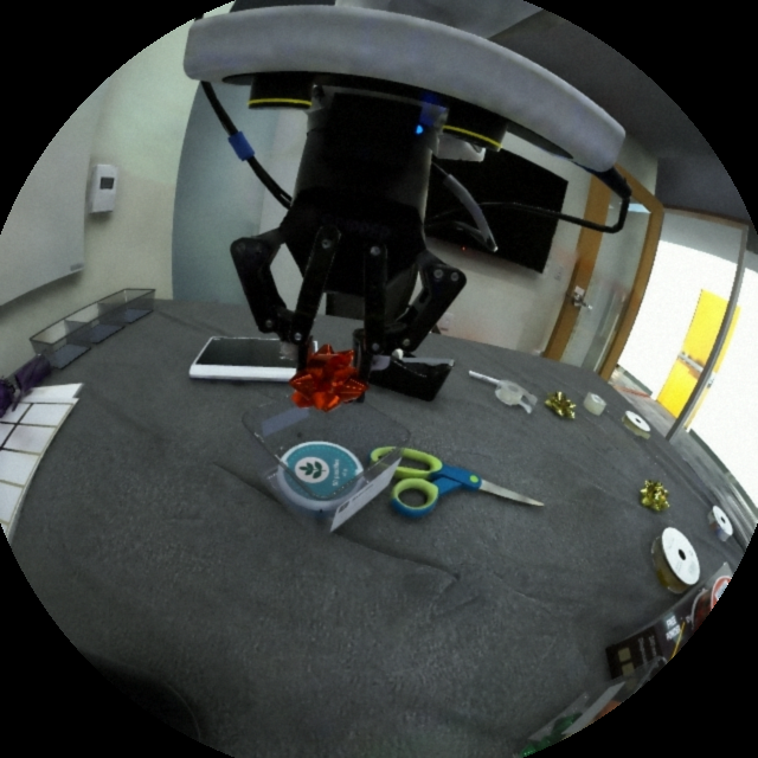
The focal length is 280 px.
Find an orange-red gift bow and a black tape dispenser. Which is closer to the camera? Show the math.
Orange-red gift bow: pixel (335, 380), depth ≈ 16.7 cm
Black tape dispenser: pixel (428, 384), depth ≈ 39.6 cm
Comparison: 16.7 < 39.6
Closer: orange-red gift bow
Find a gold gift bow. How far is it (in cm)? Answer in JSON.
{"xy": [649, 494], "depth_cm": 26.2}
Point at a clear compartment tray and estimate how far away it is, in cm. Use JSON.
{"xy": [97, 327], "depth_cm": 33.7}
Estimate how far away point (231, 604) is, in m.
0.128
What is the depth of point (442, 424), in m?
0.362
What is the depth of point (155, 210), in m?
0.548
